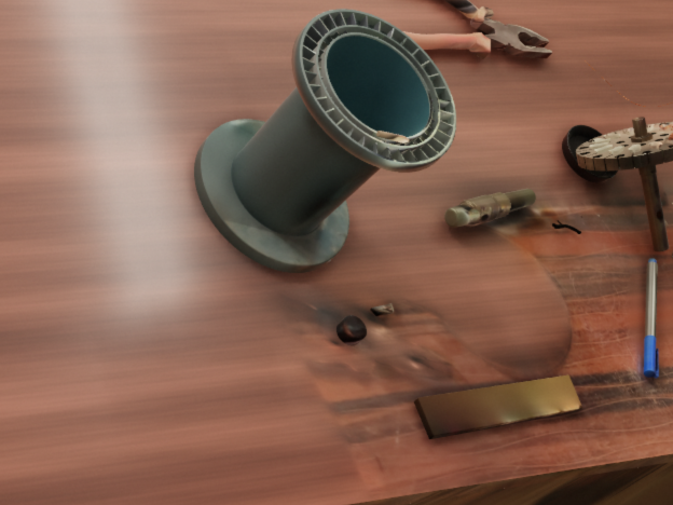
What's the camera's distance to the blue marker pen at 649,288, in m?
2.52 meters

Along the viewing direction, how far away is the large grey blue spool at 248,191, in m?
2.26 meters

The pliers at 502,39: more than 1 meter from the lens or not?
yes

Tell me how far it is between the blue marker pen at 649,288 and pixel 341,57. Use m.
0.46 meters

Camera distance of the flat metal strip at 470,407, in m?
2.30 meters

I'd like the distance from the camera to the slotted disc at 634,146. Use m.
2.51 meters

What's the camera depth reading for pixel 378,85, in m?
2.25 meters

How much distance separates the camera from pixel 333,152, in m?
2.19 meters

